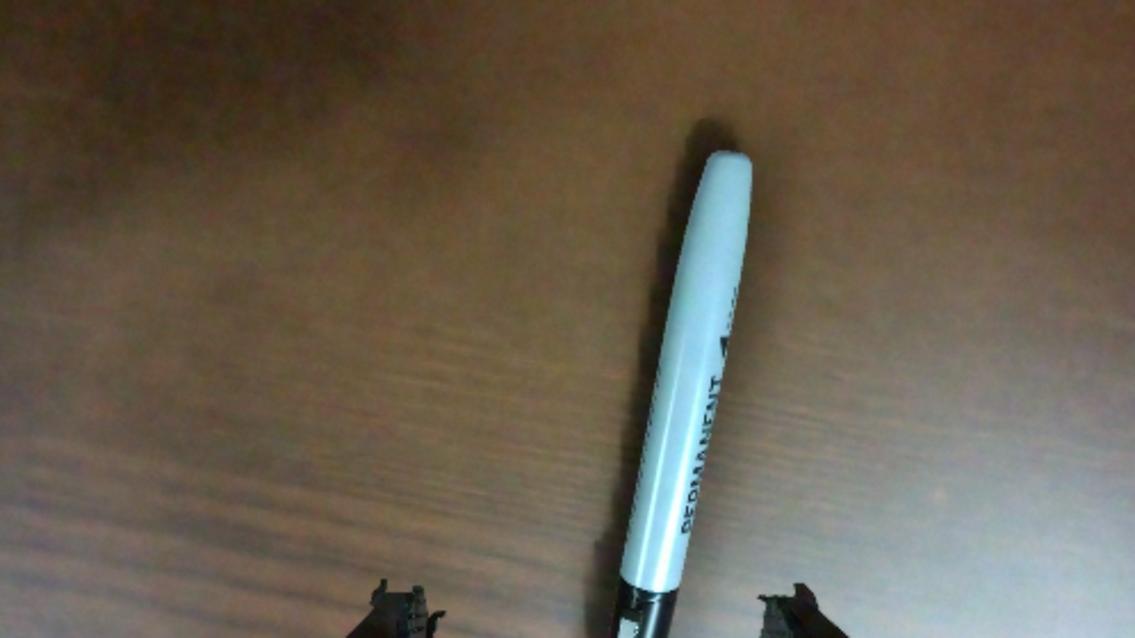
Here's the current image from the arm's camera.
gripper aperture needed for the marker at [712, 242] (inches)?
0.5 in
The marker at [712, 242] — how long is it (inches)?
3.4 in
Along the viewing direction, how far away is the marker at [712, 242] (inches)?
5.9 in
